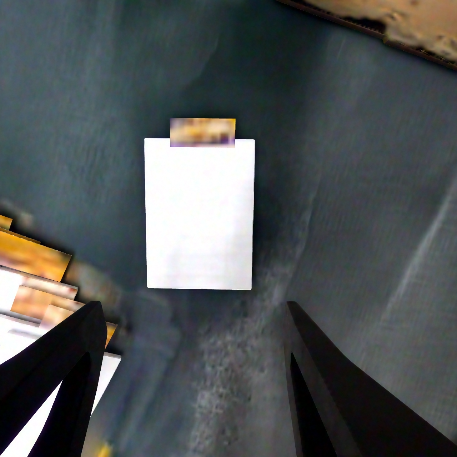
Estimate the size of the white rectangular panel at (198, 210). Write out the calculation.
Real size ≈ 6.5 cm
Edges: (197, 289), (200, 118)
Apparent size = sqrt((200 - 197)^2 + (289 - 118)^2) = 171 px
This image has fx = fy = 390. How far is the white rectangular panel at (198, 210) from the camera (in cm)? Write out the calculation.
Depth = focal length * real size / apparent size = 390 * 6.5 / 171 = 14.8 cm
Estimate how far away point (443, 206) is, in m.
0.149
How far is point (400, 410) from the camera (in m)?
0.066
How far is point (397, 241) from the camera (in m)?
0.151
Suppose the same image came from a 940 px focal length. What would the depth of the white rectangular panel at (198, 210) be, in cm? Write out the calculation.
Depth = focal length * real size / apparent size = 940 * 6.5 / 171 = 35.7 cm
